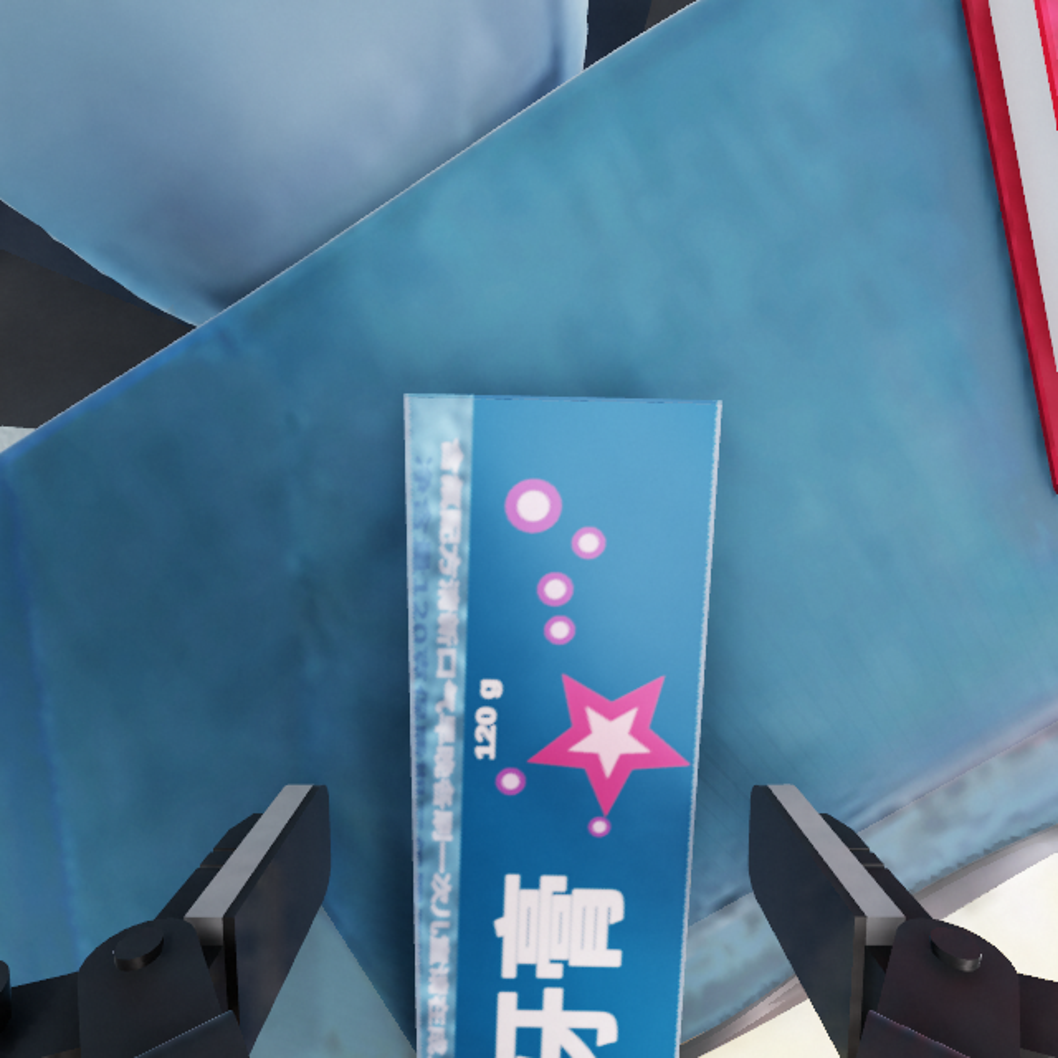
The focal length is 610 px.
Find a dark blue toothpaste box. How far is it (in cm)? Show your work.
Location: (599, 847)
Edge pixels: (409, 725), (700, 725)
Size in pixels = 700 - 409 = 291 px
True size ~ 4.9 cm
Distance = focal length * true size / size in pixels = 610 * 4.9 / 291 = 10.3 cm
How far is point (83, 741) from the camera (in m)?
0.142
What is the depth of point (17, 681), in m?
0.141
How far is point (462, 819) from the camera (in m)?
0.106
